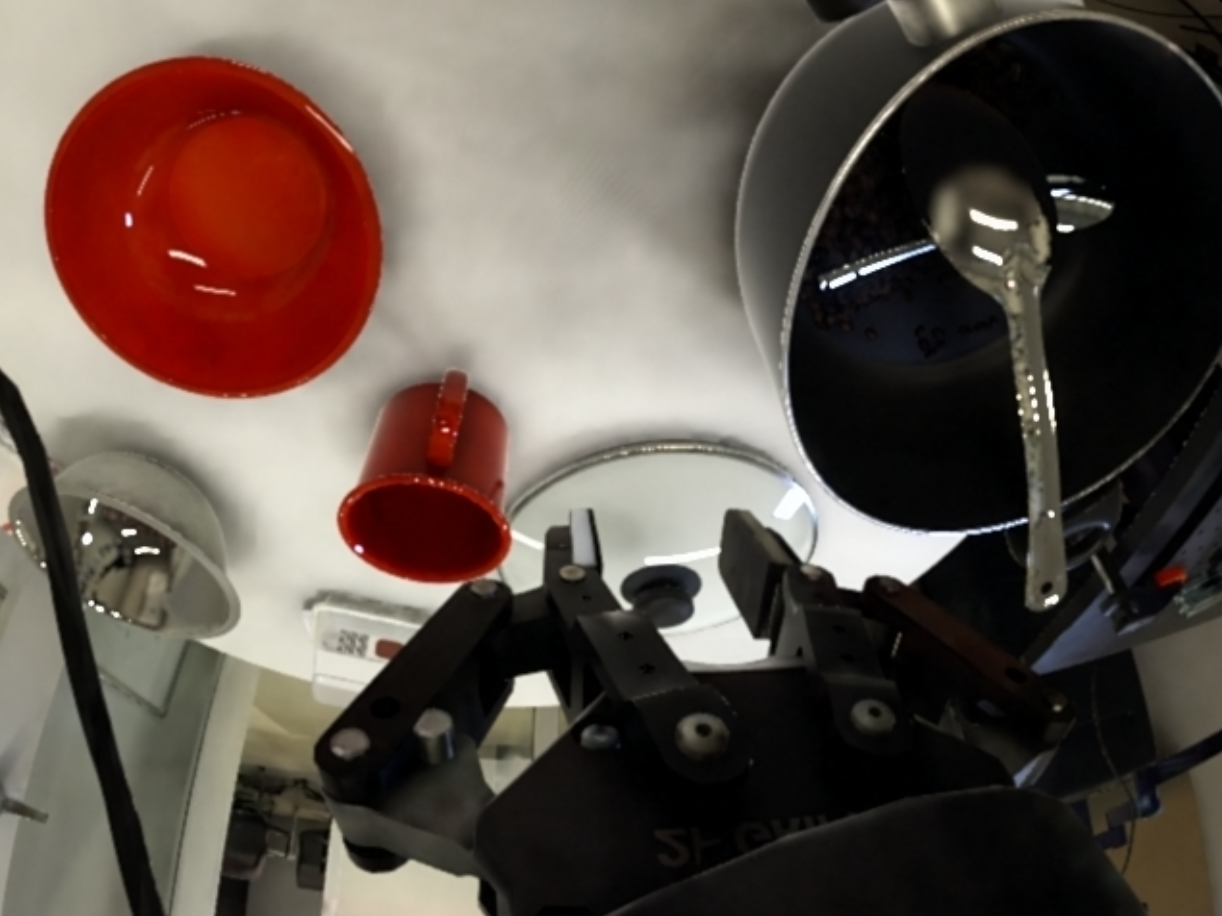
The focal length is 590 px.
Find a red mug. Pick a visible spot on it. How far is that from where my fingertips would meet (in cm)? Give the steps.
Where the fingertips would meet: pixel (657, 538), depth ≈ 17.1 cm
Red mug: pixel (408, 472), depth ≈ 27.3 cm
Forward = object depth - fingertip depth = 27.3 - 17.1 = 10.2 cm
Right of the fingertips ≈ -9.8 cm
Down from the fingertips ≈ -3.1 cm
Distance = √(forward² + right² + down²) = √(10.2² + (-9.8)² + (-3.1)²) = 14.5 cm
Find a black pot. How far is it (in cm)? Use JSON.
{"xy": [868, 449], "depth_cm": 27.5}
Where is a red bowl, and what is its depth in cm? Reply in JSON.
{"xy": [216, 278], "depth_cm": 25.1}
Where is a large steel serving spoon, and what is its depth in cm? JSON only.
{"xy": [988, 179], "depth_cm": 15.6}
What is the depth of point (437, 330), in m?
0.29
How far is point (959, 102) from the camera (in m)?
0.15
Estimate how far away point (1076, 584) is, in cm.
119.8
